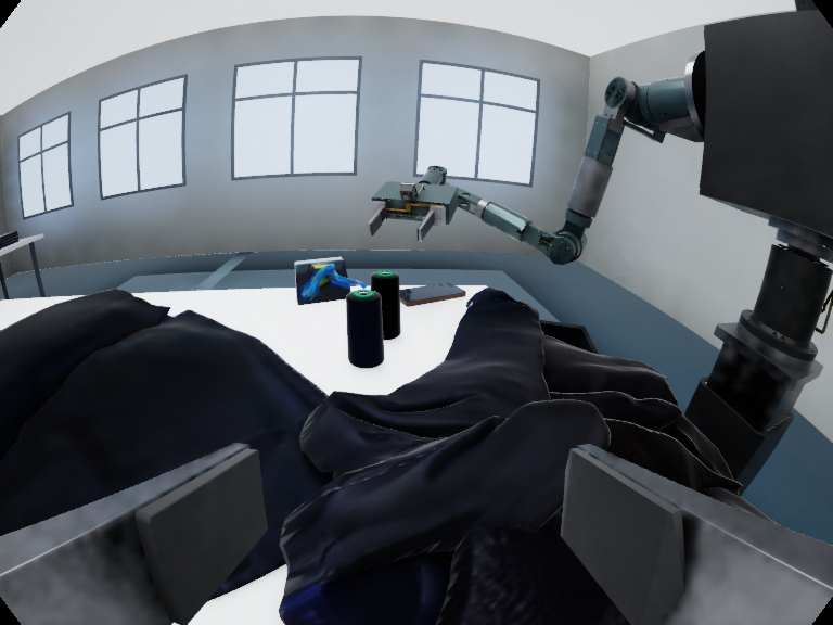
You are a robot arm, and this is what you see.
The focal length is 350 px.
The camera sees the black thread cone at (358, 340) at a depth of 48.0 centimeters.
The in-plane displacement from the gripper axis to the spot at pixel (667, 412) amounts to 27.4 centimeters to the right and 4.3 centimeters down.
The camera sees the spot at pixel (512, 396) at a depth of 33.4 centimeters.
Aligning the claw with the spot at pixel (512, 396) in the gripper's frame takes 9.8 centimeters to the right and 1.6 centimeters down.
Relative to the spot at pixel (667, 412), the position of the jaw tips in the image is lower.
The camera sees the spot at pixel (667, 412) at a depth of 29.7 centimeters.
